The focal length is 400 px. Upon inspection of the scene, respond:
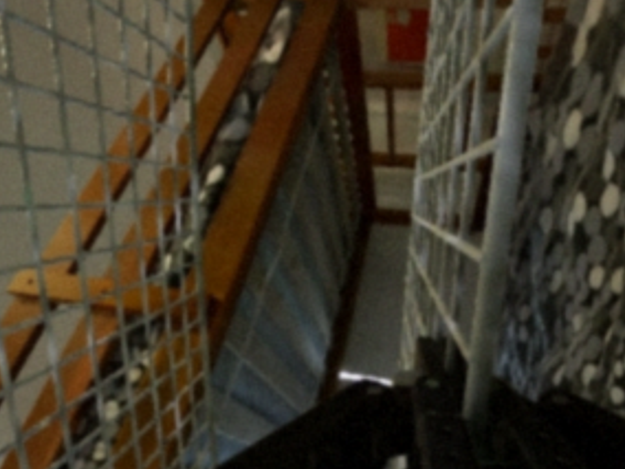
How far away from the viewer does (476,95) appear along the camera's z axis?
0.397 feet

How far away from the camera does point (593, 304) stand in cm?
66.4

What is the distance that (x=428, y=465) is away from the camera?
7.4 cm

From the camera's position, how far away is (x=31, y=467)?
1.967ft

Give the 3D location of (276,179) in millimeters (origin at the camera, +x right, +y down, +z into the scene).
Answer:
(-64, -100, 882)

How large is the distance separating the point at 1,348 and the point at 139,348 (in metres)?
0.55

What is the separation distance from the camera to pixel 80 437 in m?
0.63

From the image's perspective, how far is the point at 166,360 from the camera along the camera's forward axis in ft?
2.17

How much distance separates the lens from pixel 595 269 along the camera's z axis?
26.43 inches

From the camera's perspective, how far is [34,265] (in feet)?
0.70

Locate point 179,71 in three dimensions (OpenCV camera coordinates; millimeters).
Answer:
(-317, -388, 1156)

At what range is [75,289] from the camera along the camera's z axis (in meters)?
0.76

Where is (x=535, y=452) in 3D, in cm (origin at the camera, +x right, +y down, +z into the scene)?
(5.0, 4.9, 7.6)

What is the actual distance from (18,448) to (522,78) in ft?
0.83
